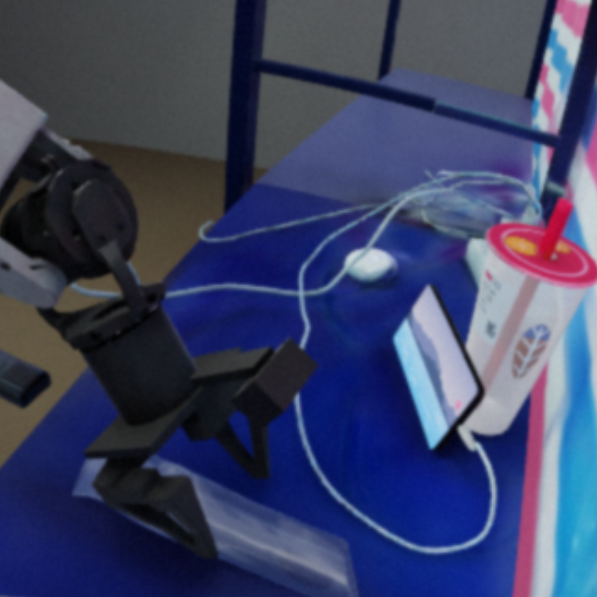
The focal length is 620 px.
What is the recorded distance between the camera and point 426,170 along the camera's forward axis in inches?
41.64

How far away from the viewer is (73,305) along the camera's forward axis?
1925 millimetres

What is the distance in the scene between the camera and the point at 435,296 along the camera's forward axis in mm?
569

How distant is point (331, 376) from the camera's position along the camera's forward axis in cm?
57.0

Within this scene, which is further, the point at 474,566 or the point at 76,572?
the point at 474,566

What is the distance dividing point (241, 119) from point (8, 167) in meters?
0.628

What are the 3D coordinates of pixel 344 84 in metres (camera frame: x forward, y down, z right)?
(0.830, -0.298, 0.062)

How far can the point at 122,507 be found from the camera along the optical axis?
13.86 inches

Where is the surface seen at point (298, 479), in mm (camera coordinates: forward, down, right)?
(462, 138, 0)

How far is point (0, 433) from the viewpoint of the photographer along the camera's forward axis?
1436 mm

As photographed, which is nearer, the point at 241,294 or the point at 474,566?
the point at 474,566

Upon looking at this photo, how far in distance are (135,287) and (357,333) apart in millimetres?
342

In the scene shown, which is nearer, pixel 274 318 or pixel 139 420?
pixel 139 420

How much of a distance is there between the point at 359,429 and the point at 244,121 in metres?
0.547

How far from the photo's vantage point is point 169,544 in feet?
1.315

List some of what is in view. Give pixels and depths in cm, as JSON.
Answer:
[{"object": "cup", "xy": [533, 292], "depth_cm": 42.7}]

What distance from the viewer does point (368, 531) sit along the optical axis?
0.426m

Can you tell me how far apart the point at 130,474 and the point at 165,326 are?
9.1 centimetres
